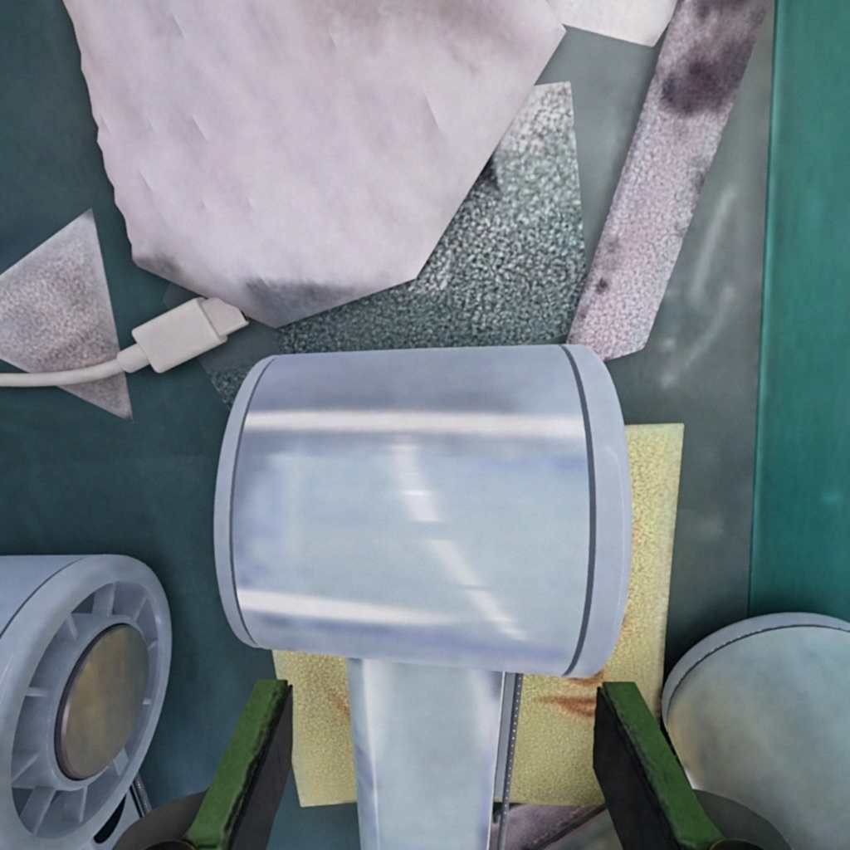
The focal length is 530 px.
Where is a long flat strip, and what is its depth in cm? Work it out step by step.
Position in the image: (682, 158)
Opposite edges: (625, 158), (703, 186)
Apparent span = sqrt((703 - 625)^2 + (186 - 158)^2) = 83 px
True span ≈ 1.7 cm
Depth = focal length * true span / apparent span = 530 * 1.7 / 83 = 10.9 cm
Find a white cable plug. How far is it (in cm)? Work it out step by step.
Position in the image: (164, 343)
Opposite edges: (119, 364), (235, 307)
Apparent span = sqrt((235 - 119)^2 + (364 - 307)^2) = 129 px
True span ≈ 2.9 cm
Depth = focal length * true span / apparent span = 530 * 2.9 / 129 = 11.9 cm
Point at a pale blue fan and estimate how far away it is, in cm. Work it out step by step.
Position in the image: (343, 490)
Opposite edges: (223, 605), (627, 594)
Apparent span = sqrt((627 - 223)^2 + (605 - 594)^2) = 404 px
True span ≈ 5.8 cm
Depth = focal length * true span / apparent span = 530 * 5.8 / 404 = 7.6 cm
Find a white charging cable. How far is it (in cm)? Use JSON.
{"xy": [11, 378], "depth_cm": 12.1}
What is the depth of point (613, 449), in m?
0.074
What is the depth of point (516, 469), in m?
0.074
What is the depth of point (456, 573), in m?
0.074
